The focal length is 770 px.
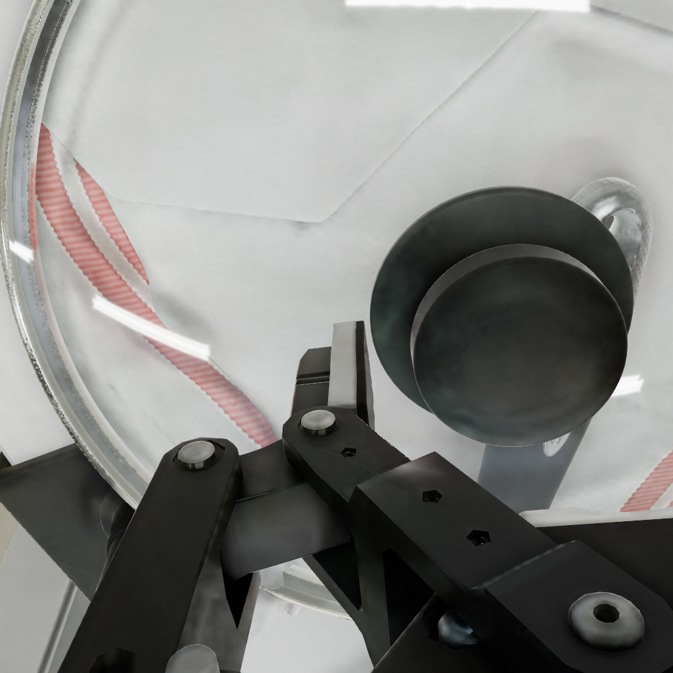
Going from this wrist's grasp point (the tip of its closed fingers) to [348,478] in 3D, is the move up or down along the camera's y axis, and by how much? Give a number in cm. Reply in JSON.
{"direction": "down", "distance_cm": 2.0}

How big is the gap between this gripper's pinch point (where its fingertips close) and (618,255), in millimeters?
28

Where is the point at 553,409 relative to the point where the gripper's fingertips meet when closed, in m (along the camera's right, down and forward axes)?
(0.005, 0.016, -0.010)

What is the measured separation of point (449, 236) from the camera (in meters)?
0.17

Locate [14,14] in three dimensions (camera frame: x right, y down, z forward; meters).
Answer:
(-0.081, -0.081, 0.196)

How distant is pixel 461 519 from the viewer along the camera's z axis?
3.48 inches

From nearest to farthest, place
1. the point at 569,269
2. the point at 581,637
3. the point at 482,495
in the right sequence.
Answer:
the point at 581,637, the point at 482,495, the point at 569,269

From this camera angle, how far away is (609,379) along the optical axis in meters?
0.16

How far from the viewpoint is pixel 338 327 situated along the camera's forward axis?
0.15 m

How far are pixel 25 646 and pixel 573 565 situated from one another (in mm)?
621

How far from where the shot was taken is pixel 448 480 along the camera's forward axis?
0.10 m

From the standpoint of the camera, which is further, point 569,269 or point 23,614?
point 23,614

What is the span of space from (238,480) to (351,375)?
0.102ft

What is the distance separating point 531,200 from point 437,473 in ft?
0.29

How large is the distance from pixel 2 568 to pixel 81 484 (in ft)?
1.53

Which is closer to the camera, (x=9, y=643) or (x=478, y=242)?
(x=478, y=242)

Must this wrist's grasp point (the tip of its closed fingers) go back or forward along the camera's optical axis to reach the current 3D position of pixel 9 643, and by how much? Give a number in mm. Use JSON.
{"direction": "forward", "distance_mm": 429}

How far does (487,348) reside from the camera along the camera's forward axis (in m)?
0.15

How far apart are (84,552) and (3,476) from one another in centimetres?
4.2

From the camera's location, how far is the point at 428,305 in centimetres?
15.7

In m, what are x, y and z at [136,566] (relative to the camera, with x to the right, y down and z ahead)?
(-0.024, 0.028, 0.094)

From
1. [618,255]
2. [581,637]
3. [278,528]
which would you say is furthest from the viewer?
[618,255]

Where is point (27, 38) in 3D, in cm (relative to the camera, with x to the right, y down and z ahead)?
(-7.0, -6.7, 17.5)

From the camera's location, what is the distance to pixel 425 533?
8.7cm

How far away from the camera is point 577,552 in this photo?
7.8cm

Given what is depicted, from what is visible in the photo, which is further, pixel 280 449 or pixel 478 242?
pixel 478 242

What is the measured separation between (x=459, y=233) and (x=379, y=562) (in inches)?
3.49
